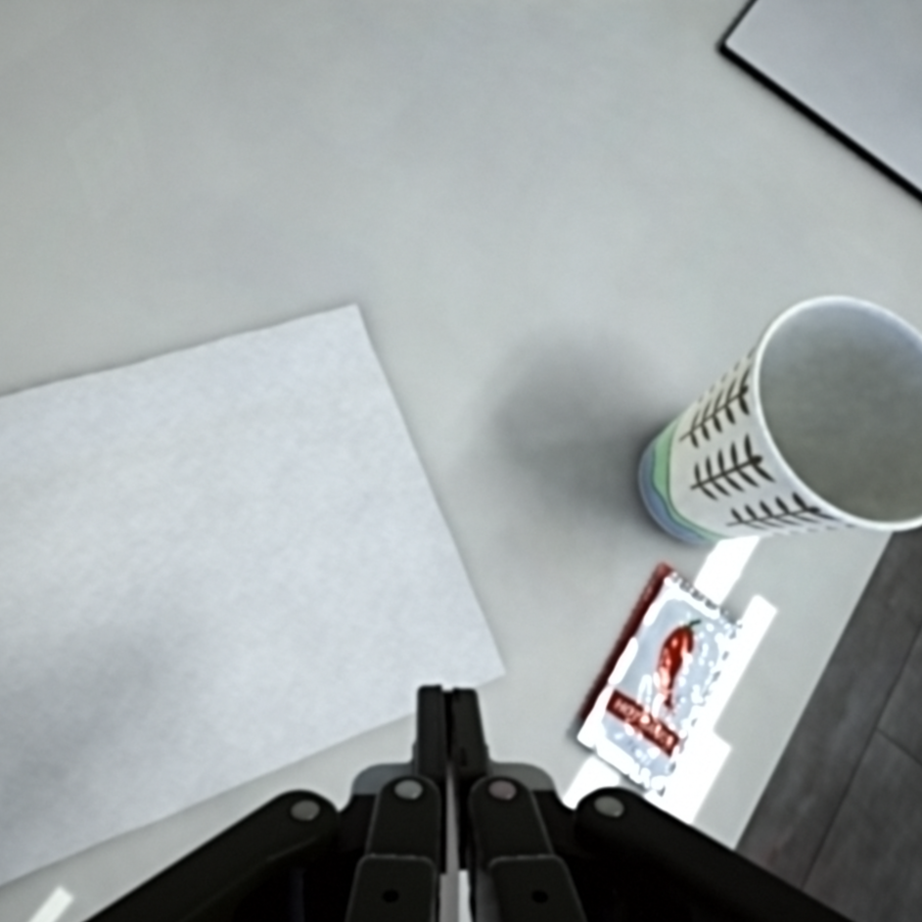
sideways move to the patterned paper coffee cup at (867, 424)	right: 18.2 cm
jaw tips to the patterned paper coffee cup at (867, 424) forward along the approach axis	13.9 cm
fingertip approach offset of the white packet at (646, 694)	13.3 cm
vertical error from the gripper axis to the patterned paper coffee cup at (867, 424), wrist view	up: 5.8 cm
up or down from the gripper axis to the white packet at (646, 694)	down
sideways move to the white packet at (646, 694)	right: 9.4 cm
